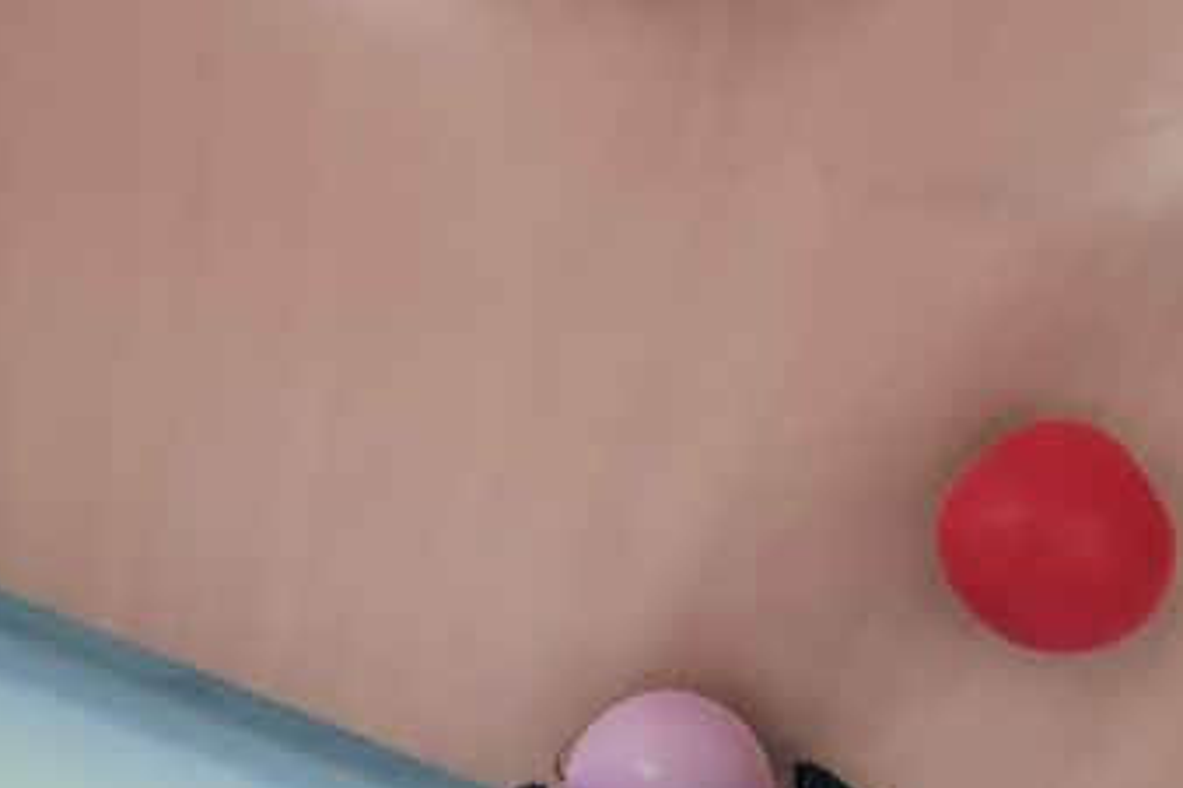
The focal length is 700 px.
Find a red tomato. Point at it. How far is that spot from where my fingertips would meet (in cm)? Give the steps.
Where the fingertips would meet: at (737, 768), depth ≈ 20.2 cm
Red tomato: at (1023, 551), depth ≈ 13.6 cm
Forward = object depth - fingertip depth = 13.6 - 20.2 = -6.6 cm
Right of the fingertips ≈ 5.2 cm
Down from the fingertips ≈ -6.7 cm
Straight-line distance = √(forward² + right² + down²) = √((-6.6)² + 5.2² + (-6.7)²) = 10.7 cm
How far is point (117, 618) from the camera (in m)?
0.23
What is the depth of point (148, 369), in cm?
20.9
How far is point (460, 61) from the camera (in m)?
0.17
